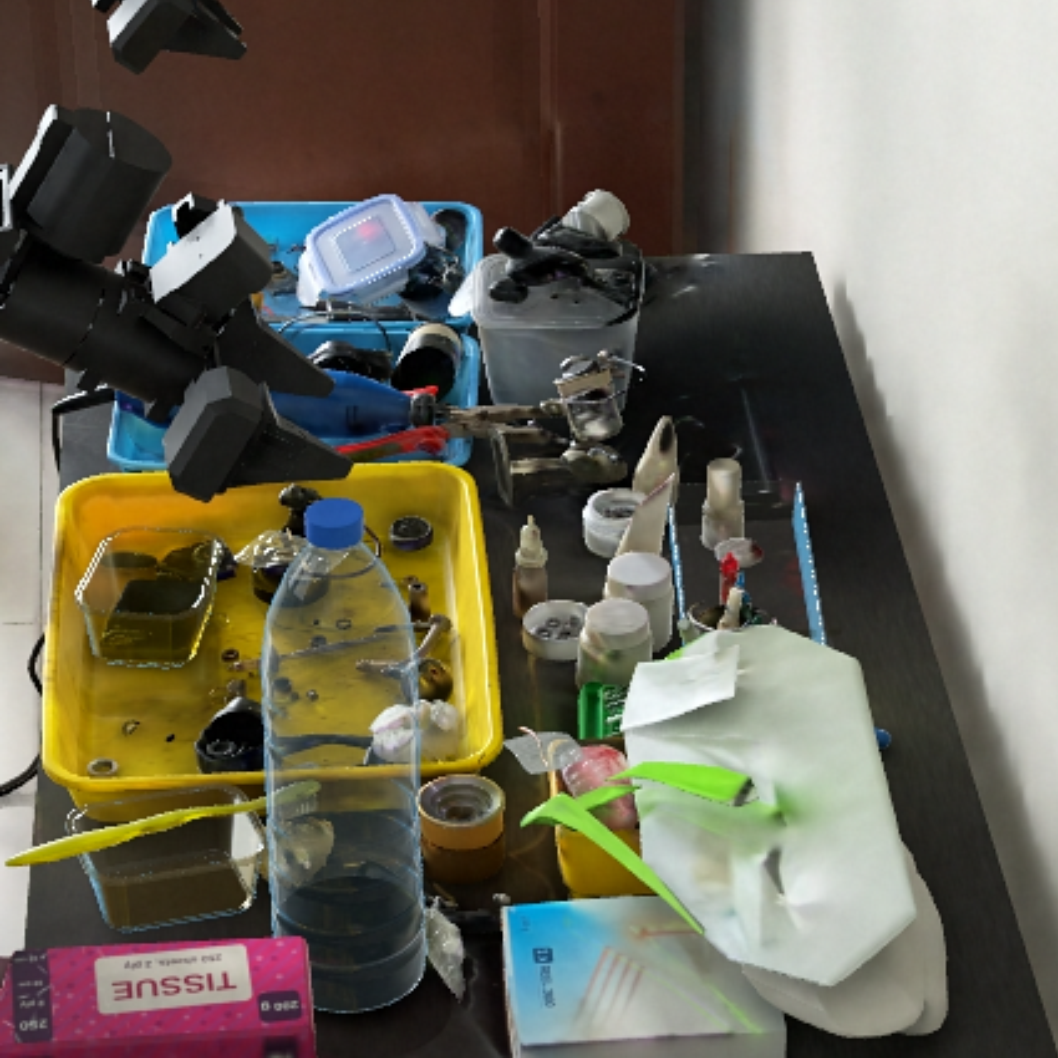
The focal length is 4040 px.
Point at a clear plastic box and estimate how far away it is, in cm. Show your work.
Position in the image: (130, 571)
Opposite edges: (82, 581), (211, 608)
Size in pixels = √((211 − 82)² + (608 − 581)²) = 132 px
Real size ≈ 8.6 cm
Depth = focal length × real size / size in pixels = 4040 × 8.6 / 132 = 263.2 cm
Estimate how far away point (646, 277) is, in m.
3.059
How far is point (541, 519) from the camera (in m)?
2.776
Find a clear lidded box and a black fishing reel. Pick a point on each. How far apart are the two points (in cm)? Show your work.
Clear lidded box: at (387, 230), depth ≈ 302.9 cm
Black fishing reel: at (593, 217), depth ≈ 289.9 cm
Difference across the image ≈ 16.1 cm
Depth difference = 302.9 − 289.9 = 13.0 cm
Distance = √(difference across the image² + depth difference²) = √(16.1² + 13.0²) = 20.7 cm
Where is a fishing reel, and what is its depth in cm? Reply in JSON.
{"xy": [588, 397], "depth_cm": 278.3}
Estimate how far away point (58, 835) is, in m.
2.444
